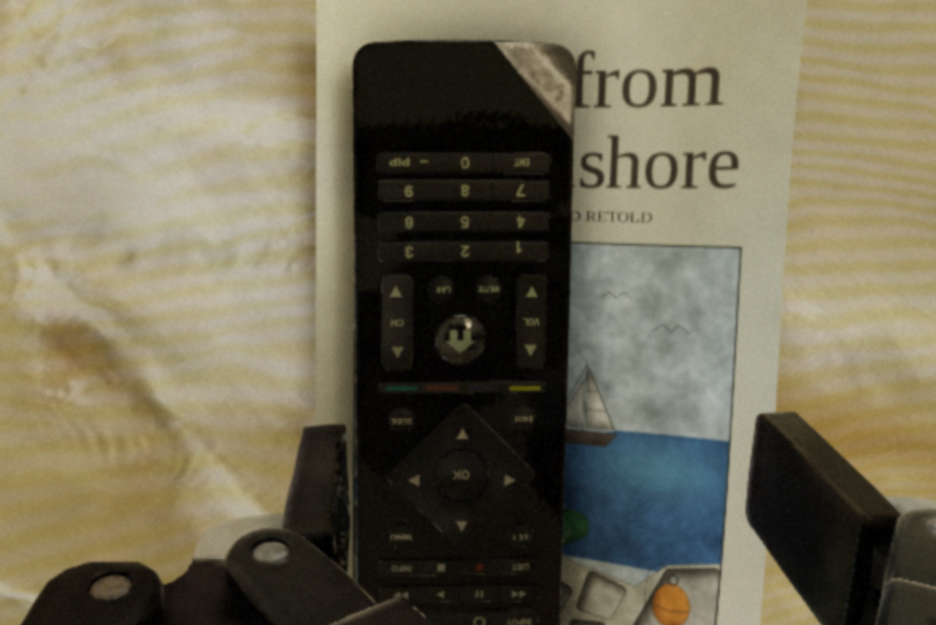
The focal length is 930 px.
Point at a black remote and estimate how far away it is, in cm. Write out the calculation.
Position in the image: (444, 273)
Opposite edges: (355, 347), (568, 347)
Size in the image = 568 − 355 = 213 px
Physical size ≈ 5.4 cm
Distance = focal length × physical size / size in the image = 930 × 5.4 / 213 = 23.6 cm
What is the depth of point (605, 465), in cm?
25.0
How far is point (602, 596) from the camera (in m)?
0.250
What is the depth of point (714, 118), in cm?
23.3
